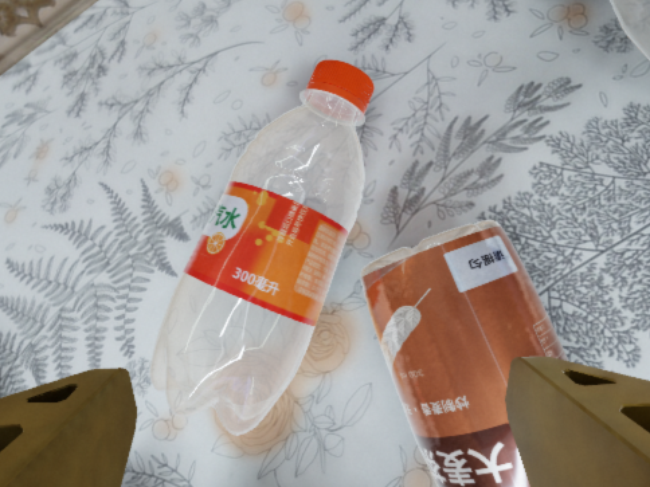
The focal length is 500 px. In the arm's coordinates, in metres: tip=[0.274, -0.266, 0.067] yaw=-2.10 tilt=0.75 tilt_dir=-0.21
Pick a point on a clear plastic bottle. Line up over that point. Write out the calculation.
Clear plastic bottle: at (242, 256)
Where the gripper would land: (391, 359)
Offset right in the picture ≈ -0.052 m
Offset up in the picture ≈ 0.037 m
Picture right, in the arm's axes = (cos(yaw), sin(yaw)) = (cos(-2.10), sin(-2.10)) = (-0.505, -0.863)
Picture up, in the arm's axes = (-sin(yaw), cos(yaw)) = (0.863, -0.505)
Move = offset right × picture right + offset up × picture up = -0.052 × (-0.505, -0.863) + 0.037 × (0.863, -0.505) = (0.058, 0.026) m
Target = tip + move = (0.274, -0.266) + (0.058, 0.026) = (0.332, -0.240) m
Length of the move = √(0.058² + 0.026²) = 0.064 m
Lined up before moving (within 0.02 m)? 0.064 ≥ 0.02, so no
